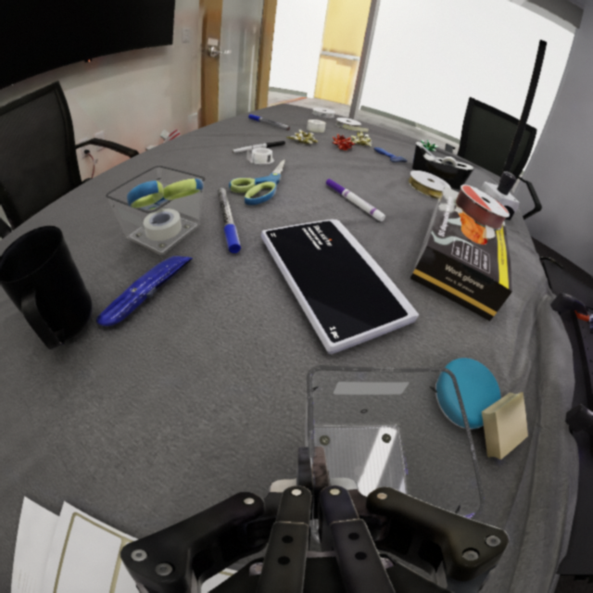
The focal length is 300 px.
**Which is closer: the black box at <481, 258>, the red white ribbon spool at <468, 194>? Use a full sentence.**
Depth-wise, of the black box at <481, 258> and the red white ribbon spool at <468, 194>, the nearer is the black box.

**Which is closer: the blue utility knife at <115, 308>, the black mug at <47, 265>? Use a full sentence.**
Depth-wise, of the blue utility knife at <115, 308> and the black mug at <47, 265>, the nearer is the black mug.

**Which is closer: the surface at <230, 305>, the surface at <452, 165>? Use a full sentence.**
Depth-wise, of the surface at <230, 305> and the surface at <452, 165>, the nearer is the surface at <230, 305>.

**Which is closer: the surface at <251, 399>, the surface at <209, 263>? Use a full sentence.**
Depth-wise, of the surface at <251, 399> and the surface at <209, 263>, the nearer is the surface at <251, 399>.

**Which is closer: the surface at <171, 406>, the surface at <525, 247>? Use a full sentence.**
Depth-wise, of the surface at <171, 406> and the surface at <525, 247>, the nearer is the surface at <171, 406>.

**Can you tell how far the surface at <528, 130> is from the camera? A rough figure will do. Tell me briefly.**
The camera depth at the surface at <528, 130> is 114 cm.

